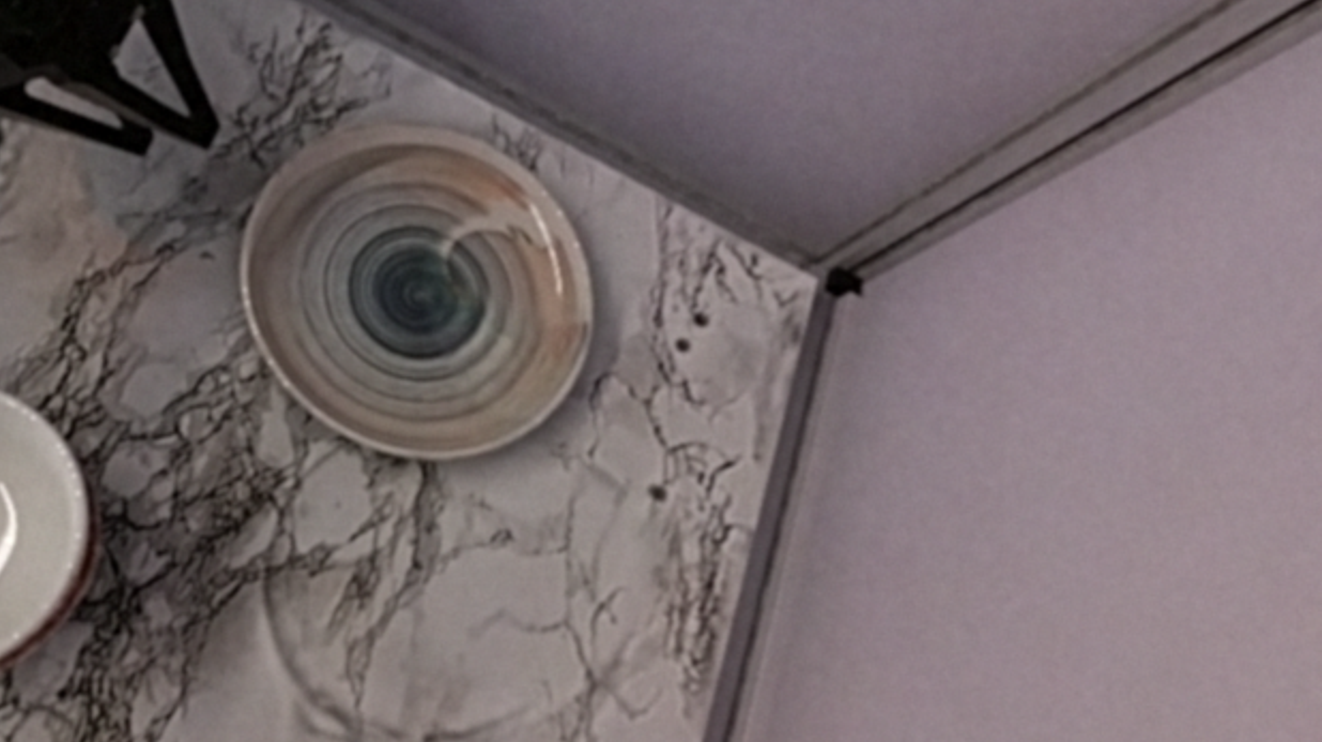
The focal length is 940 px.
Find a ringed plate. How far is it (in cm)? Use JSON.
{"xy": [480, 328], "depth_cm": 53.2}
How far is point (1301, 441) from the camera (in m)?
0.336
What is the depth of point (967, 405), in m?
0.511
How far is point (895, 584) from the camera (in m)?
0.504
